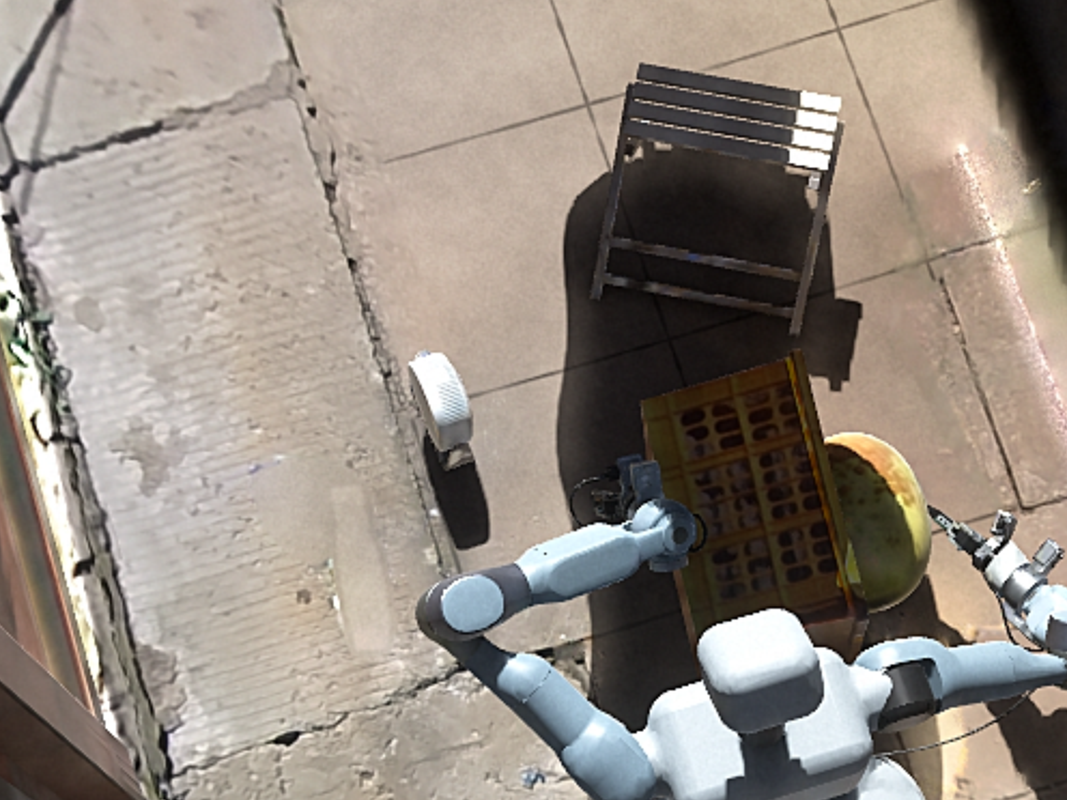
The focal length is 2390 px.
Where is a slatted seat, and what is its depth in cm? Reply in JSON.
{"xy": [642, 115], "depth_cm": 421.4}
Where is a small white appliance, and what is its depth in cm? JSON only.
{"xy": [446, 386], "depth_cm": 419.2}
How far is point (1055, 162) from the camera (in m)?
4.454
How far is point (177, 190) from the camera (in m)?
4.527
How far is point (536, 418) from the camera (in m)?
4.397
